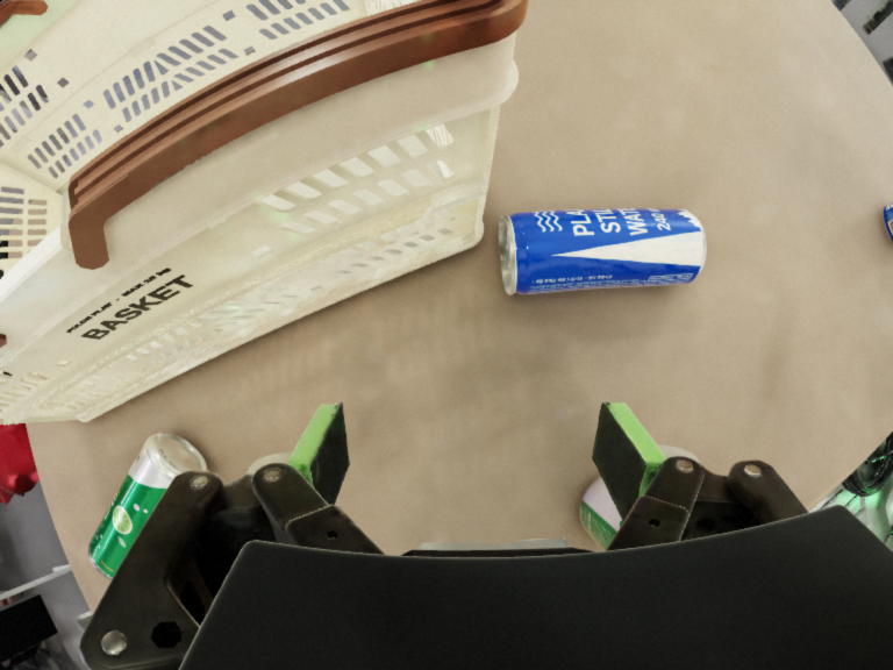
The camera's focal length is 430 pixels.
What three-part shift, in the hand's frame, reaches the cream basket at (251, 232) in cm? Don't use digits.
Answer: Left: nine centimetres, up: six centimetres and forward: three centimetres
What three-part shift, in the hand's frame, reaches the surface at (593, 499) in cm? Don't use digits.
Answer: Right: eight centimetres, down: ten centimetres and forward: seven centimetres
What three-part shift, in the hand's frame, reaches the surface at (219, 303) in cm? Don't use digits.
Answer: Left: thirteen centimetres, up: three centimetres and forward: six centimetres
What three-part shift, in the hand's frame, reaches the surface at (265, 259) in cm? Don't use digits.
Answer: Left: nine centimetres, up: five centimetres and forward: six centimetres
